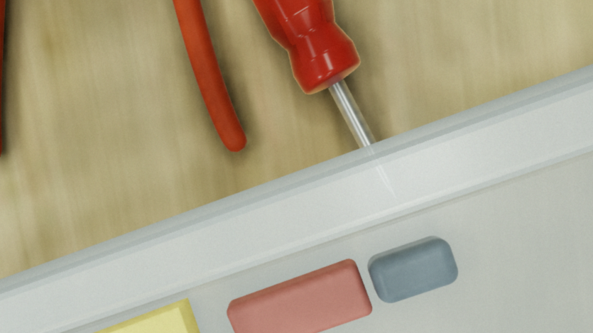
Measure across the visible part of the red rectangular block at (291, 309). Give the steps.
Real span ≈ 5.3 cm
Opposite edges: (233, 331), (364, 284)
Span in the image = sqrt((364 - 233)^2 + (331 - 284)^2) = 139 px
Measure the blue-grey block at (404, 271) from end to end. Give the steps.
Real span ≈ 3.1 cm
Opposite edges: (372, 282), (453, 255)
Span in the image = sqrt((453 - 372)^2 + (282 - 255)^2) = 85 px
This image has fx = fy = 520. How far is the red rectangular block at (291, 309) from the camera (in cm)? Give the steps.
Distance from the camera = focal length * real span / span in the image = 520 * 5.3 / 139 = 19.8 cm
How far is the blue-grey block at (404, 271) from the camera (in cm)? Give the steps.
Distance from the camera = focal length * real span / span in the image = 520 * 3.1 / 85 = 19.0 cm
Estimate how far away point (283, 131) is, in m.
0.21
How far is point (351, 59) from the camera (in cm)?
18.1
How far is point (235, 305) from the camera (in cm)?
20.2
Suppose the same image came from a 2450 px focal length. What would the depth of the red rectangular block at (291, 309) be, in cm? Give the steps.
Distance from the camera = focal length * real span / span in the image = 2450 * 5.3 / 139 = 93.4 cm
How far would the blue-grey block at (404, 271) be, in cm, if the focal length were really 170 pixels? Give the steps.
Distance from the camera = focal length * real span / span in the image = 170 * 3.1 / 85 = 6.2 cm
